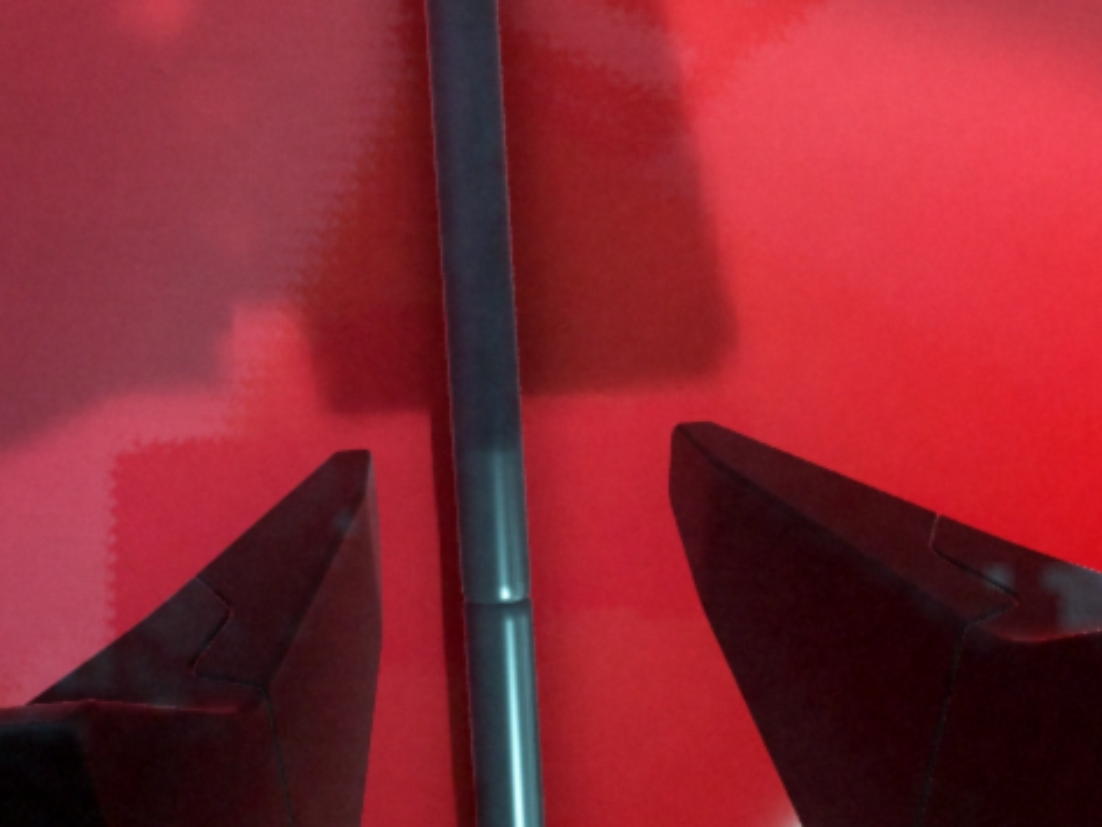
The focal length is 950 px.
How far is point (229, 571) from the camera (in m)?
0.076
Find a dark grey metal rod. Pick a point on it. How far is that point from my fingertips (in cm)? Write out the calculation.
Where the fingertips would meet: at (522, 479), depth ≈ 11.1 cm
Dark grey metal rod: at (485, 436), depth ≈ 14.5 cm
Ahead = object depth − fingertip depth = 14.5 − 11.1 = 3.4 cm
Right of the fingertips ≈ -0.3 cm
Down from the fingertips ≈ -0.5 cm
Straight-line distance = √(ahead² + right² + down²) = √(3.4² + (-0.3)² + (-0.5)²) = 3.4 cm
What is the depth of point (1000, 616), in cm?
6.1
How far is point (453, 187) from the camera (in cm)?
14.3
